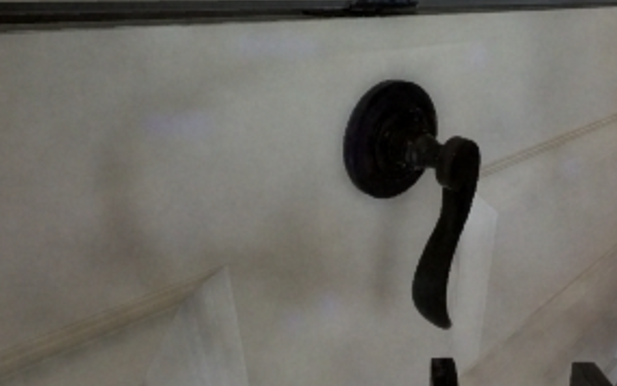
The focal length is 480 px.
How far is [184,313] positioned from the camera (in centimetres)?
23.9

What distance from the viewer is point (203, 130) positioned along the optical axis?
204mm

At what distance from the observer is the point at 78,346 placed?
217 mm

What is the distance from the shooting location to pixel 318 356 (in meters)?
0.286

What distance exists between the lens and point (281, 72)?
0.214 meters

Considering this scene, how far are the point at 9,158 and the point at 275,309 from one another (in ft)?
0.424

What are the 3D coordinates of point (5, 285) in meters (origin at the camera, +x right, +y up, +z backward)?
(-0.094, -0.032, -0.185)

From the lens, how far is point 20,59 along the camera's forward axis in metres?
0.168

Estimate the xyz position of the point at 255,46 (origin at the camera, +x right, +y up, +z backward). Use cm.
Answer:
(-1.6, 5.7, -20.5)

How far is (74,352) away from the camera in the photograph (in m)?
0.217

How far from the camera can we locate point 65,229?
0.189 meters

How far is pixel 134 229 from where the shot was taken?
20.2cm

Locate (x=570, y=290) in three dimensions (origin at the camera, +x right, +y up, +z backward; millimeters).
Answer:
(344, -127, -546)
